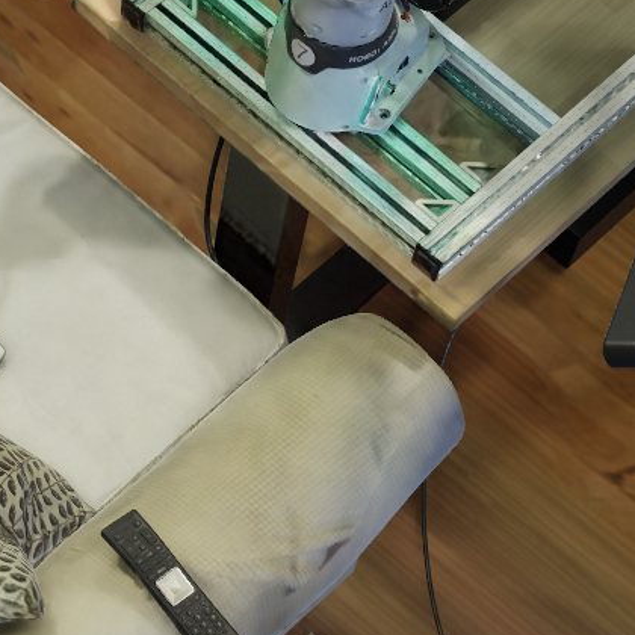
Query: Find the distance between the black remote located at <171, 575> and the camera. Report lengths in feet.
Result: Around 7.8 feet
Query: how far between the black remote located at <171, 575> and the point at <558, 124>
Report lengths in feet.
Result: Around 2.3 feet
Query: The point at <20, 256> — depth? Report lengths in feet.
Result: Around 9.2 feet
